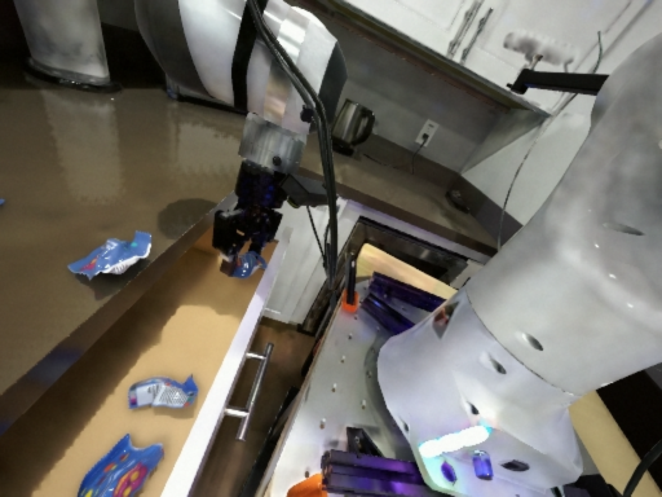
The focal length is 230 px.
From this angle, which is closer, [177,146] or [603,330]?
[603,330]

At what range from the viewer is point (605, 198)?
147mm

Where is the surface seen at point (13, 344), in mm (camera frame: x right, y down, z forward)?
(-245, 74, 176)

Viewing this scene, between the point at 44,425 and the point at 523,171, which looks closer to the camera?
the point at 44,425

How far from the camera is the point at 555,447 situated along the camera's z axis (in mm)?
190

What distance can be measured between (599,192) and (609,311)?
77mm

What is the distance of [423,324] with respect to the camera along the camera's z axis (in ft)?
0.828

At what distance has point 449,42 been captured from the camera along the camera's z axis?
0.772 m

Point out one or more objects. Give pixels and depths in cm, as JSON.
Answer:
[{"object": "blue sachet", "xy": [102, 479], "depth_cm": 23.7}, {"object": "silver electric kettle", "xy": [351, 131], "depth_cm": 97.1}]

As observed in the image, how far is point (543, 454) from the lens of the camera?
0.627 feet

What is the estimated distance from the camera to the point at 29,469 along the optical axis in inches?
9.18

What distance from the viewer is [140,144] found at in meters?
0.463

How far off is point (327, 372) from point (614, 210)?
0.298 m

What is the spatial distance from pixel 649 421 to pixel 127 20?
1690mm

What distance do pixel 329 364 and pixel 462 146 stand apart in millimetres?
1364

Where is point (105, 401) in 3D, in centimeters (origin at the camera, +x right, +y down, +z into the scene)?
(-28.6, 19.4, 28.9)

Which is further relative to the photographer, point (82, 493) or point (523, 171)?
point (523, 171)

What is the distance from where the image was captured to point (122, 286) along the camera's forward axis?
239mm
